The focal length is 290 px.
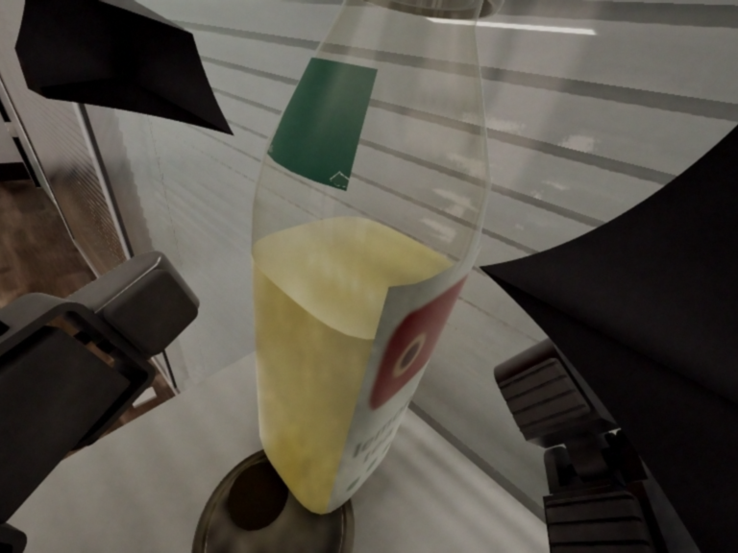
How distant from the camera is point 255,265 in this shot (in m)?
0.08

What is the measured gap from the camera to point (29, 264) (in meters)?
1.24

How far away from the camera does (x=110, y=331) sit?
0.230ft

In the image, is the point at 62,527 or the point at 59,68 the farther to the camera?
the point at 62,527

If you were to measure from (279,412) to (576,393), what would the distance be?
0.10 m

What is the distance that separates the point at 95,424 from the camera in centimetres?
7.1

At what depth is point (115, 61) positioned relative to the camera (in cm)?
1.3

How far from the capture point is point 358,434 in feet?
0.31

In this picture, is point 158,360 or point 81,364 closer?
point 81,364

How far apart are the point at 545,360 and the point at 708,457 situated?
0.08 m

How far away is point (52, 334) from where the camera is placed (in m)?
0.06

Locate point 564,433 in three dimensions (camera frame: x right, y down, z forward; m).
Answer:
(0.053, 0.043, 0.082)

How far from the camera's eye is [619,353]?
1.7cm

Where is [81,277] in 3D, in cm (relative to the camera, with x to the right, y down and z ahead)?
(-128.3, 1.0, 123.8)

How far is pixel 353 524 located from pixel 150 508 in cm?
9.0

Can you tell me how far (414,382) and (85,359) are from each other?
0.10 m

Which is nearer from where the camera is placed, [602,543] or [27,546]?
[602,543]
